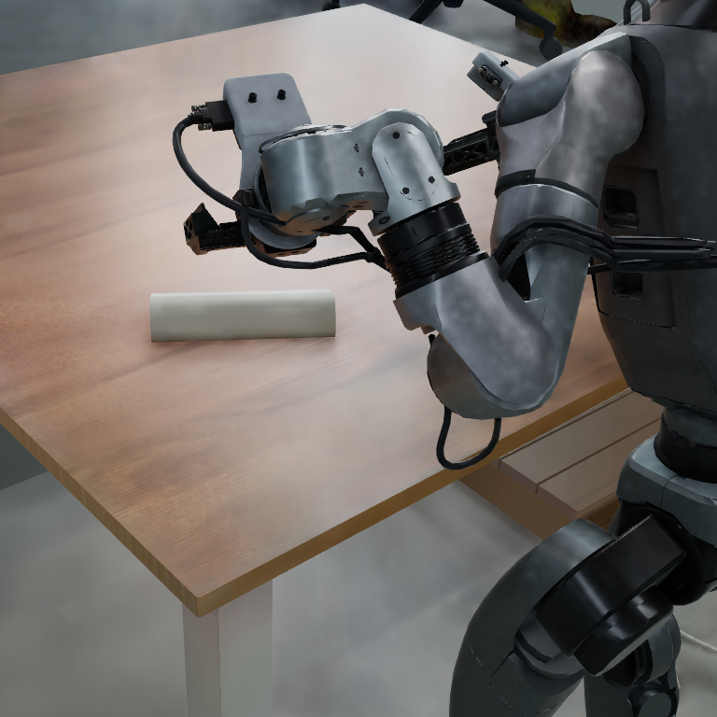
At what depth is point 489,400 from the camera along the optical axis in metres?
0.73

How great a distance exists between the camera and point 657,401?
98.2cm

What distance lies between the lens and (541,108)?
797 millimetres

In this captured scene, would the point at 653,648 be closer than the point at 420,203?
No

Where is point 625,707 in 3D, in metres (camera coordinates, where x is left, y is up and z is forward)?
(-0.294, -0.384, 1.357)

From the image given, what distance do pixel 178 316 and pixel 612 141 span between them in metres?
0.46

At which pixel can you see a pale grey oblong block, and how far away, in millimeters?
(275, 309), 1107 millimeters

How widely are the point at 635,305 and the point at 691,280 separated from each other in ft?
0.19

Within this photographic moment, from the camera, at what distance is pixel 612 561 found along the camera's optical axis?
0.96 metres

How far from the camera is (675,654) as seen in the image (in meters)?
1.35

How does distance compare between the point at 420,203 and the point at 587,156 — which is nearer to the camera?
the point at 420,203

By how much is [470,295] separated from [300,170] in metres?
0.12

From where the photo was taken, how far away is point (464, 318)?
725mm

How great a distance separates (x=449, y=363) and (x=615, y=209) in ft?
0.74

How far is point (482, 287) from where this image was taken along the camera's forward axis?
731 millimetres

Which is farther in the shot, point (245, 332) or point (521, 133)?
point (245, 332)

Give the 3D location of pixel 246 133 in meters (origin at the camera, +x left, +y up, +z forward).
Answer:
(0.072, 0.145, 0.798)

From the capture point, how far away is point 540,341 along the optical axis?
74.4 centimetres
